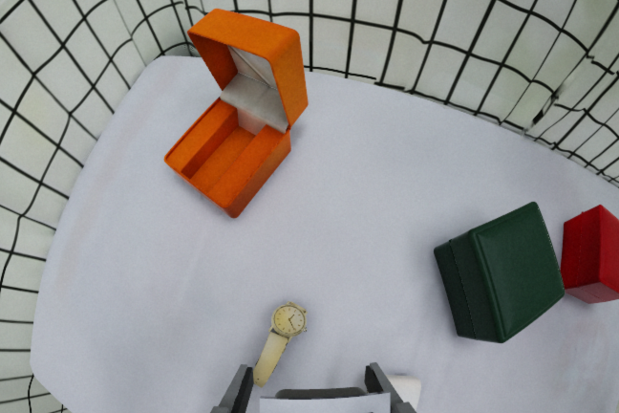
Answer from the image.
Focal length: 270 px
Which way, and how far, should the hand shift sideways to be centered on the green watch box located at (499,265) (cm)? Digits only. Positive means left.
-15.9
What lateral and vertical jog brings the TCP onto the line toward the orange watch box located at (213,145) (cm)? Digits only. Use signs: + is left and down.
10.5, -17.3
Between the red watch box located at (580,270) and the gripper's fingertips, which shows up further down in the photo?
The gripper's fingertips
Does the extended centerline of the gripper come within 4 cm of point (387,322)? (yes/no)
No
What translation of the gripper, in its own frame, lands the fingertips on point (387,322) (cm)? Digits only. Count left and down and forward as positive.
-8.2, 1.5, 11.1
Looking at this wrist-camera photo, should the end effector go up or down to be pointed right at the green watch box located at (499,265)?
up
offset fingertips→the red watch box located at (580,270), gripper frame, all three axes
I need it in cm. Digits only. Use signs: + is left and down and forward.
-34.7, -1.1, 6.6
